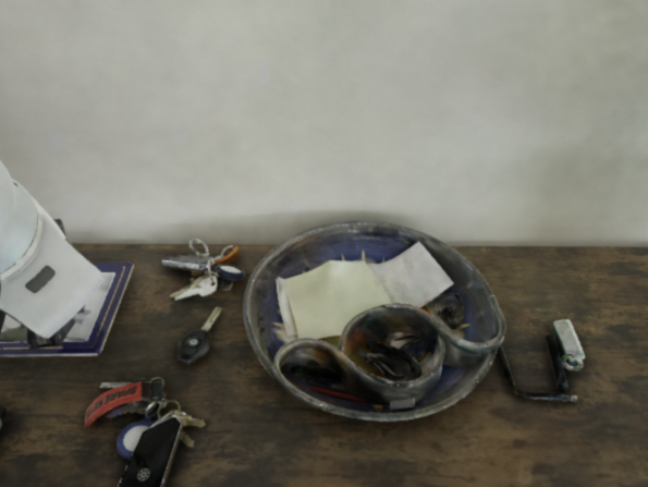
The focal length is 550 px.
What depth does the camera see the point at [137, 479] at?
Roughly 473 mm.
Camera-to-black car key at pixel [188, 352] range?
Roughly 582 mm.
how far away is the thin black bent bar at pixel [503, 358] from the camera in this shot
Roughly 586 mm.
